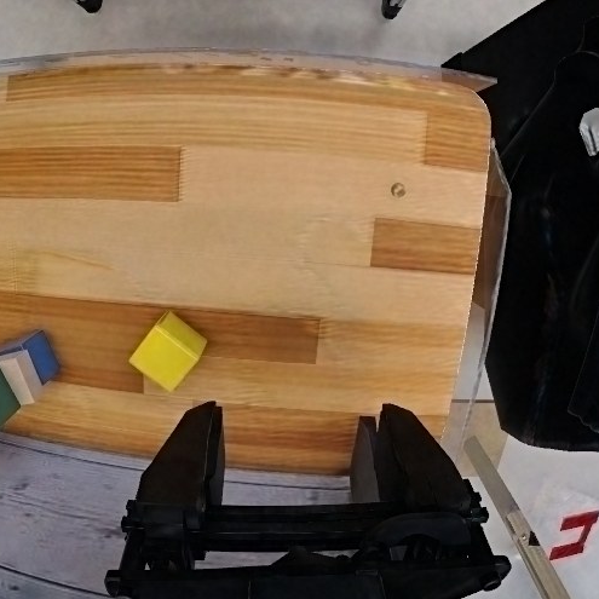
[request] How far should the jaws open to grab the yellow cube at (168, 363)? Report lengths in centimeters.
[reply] Roughly 3.0 cm
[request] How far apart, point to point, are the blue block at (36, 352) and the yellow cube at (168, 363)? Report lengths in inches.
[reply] Roughly 3.5 in
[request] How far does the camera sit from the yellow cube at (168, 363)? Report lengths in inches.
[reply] Roughly 10.0 in
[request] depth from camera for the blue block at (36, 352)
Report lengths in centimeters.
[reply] Roughly 26.7 cm
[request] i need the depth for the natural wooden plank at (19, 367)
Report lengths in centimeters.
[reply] Roughly 24.4 cm
